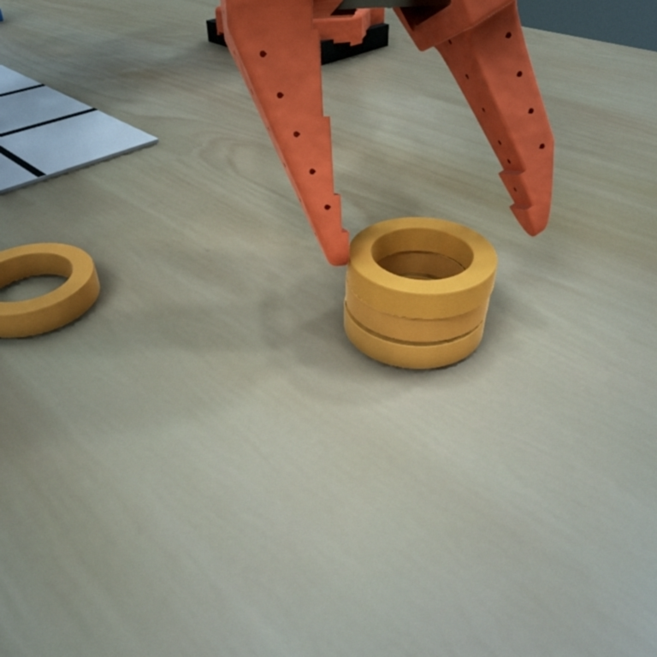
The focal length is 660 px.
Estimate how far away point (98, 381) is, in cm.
18.3
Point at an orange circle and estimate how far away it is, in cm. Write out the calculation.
Location: (378, 281)
Endpoints: (347, 268), (497, 268)
Size in pixels = 497 − 347 = 150 px
Real size ≈ 4.1 cm
Distance from the camera = focal length × real size / size in pixels = 660 × 4.1 / 150 = 18.0 cm
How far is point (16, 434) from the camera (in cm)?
16.7
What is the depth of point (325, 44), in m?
0.41
